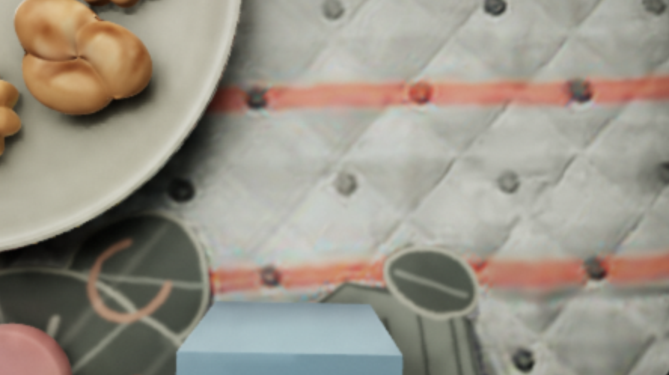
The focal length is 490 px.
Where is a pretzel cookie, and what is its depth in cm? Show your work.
Pixel: (77, 60)
Edge pixels: (13, 26), (134, 94)
Size in the image = √((134 - 13)² + (94 - 26)²) = 139 px
True size ≈ 4.6 cm
Distance from the camera = focal length × true size / size in the image = 490 × 4.6 / 139 = 16.2 cm
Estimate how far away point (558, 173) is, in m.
0.189
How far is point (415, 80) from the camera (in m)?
0.191
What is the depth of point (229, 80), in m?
0.189
